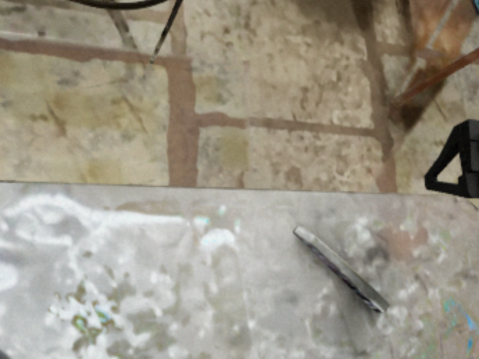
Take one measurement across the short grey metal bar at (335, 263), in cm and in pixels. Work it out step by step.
Actual span ≈ 14.7 cm
Edges: (297, 227), (385, 310)
Span in pixels = √((385 − 297)² + (310 − 227)²) = 121 px
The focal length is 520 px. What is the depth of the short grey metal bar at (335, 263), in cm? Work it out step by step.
Distance = focal length × actual span / span in pixels = 520 × 14.7 / 121 = 63.2 cm
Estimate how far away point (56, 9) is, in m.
1.39
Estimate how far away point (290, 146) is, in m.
1.55
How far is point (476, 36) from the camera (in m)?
1.91
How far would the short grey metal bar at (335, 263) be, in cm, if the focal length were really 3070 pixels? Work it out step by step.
Distance = focal length × actual span / span in pixels = 3070 × 14.7 / 121 = 373.0 cm
